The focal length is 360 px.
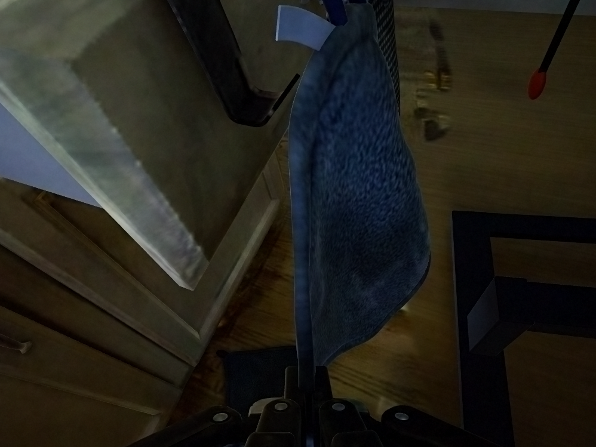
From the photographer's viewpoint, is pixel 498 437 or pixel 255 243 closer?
pixel 498 437

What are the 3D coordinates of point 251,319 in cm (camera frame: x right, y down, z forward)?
(-12.4, 25.5, 95.2)

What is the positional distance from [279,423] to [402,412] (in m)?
0.038

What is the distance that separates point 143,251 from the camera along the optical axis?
544mm

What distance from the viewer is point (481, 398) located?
68.4 centimetres

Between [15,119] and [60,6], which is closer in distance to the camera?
[60,6]

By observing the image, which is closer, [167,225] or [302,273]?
[302,273]

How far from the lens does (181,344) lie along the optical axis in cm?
68.5

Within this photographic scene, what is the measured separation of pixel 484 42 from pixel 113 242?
64.05 inches

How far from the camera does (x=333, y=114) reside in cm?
11.9

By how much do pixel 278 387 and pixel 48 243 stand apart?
24.21 inches

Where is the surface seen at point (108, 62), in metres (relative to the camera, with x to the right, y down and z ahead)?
(-0.061, -0.052, 0.117)

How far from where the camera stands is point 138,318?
1.828 feet

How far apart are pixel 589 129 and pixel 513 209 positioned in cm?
43.0

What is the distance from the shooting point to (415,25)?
1.628m

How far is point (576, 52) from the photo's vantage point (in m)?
1.374

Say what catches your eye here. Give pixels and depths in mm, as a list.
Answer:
- blue pot holder (360,215): 173 mm

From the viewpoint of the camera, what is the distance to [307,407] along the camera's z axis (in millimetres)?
131
